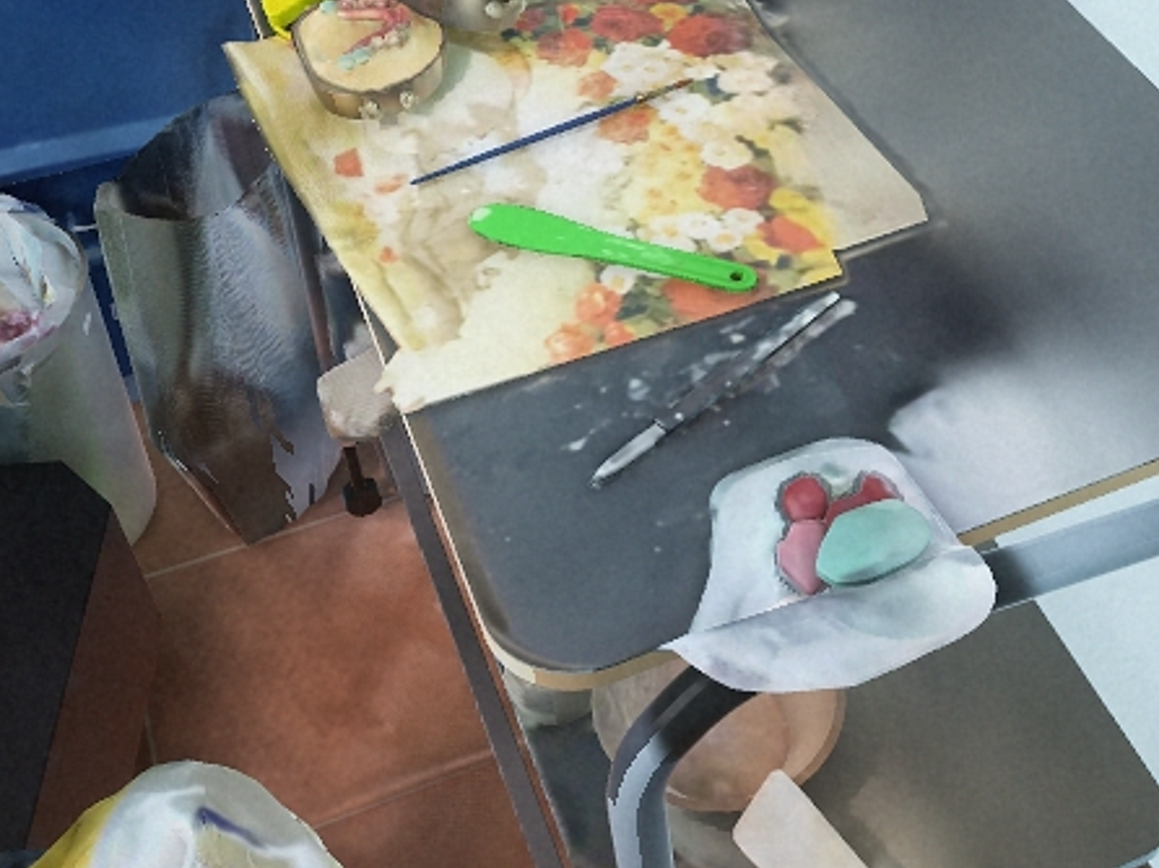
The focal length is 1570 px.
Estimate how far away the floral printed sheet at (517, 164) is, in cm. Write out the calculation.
Real span ≈ 31.2 cm
Opposite edges: (317, 228), (805, 73)
Apparent span = √((805 − 317)² + (228 − 73)²) = 512 px
Distance = focal length × real span / apparent span = 1570 × 31.2 / 512 = 95.7 cm
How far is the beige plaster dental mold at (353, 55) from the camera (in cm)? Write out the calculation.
Real span ≈ 9.1 cm
Opposite edges: (296, 55), (446, 55)
Apparent span = 446 − 296 = 150 px
Distance = focal length × real span / apparent span = 1570 × 9.1 / 150 = 95.2 cm
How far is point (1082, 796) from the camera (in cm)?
125.3
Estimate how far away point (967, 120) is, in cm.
96.2
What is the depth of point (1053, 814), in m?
1.242
